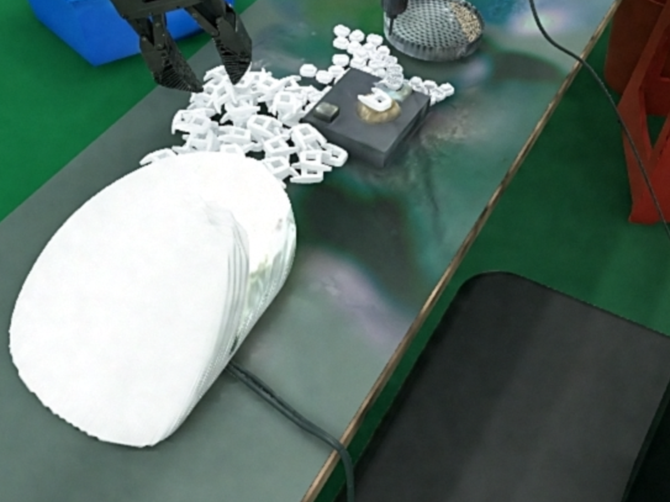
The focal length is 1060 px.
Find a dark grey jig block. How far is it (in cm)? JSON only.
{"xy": [336, 121], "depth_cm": 102.3}
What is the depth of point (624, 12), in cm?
227.5
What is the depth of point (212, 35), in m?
0.957
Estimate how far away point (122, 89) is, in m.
1.065
